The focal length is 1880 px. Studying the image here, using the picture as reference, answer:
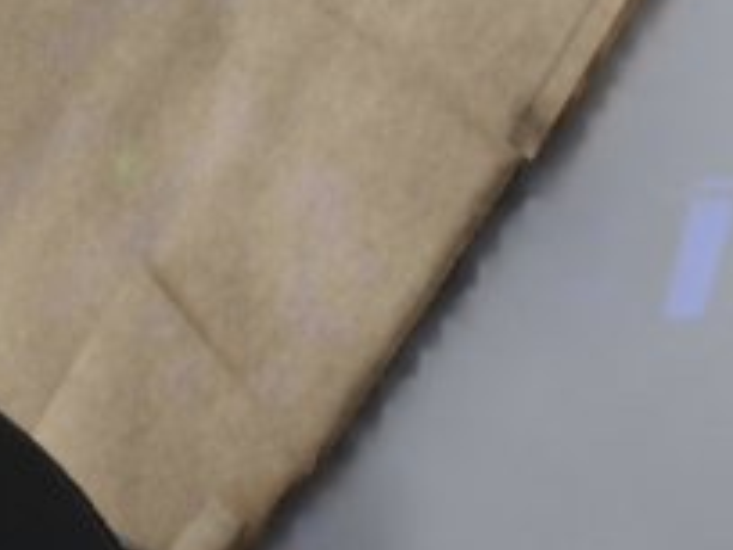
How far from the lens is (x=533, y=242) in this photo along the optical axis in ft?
1.224

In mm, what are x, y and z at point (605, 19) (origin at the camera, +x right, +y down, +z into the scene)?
(46, -49, 365)

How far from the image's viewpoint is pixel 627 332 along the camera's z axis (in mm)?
350

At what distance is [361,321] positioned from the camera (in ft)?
1.284

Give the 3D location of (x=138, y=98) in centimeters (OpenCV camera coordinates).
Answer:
(-5.6, -4.3, 47.5)

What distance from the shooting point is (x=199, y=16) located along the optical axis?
1.529ft

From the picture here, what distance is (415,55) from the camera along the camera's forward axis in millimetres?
401

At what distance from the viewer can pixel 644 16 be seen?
36.9cm

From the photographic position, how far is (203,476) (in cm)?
40.7

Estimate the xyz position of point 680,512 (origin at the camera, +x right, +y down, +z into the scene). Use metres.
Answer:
(0.056, 0.042, 0.329)

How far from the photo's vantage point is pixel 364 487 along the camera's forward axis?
387mm

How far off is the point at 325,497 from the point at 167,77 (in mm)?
127

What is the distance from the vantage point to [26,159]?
50.3cm
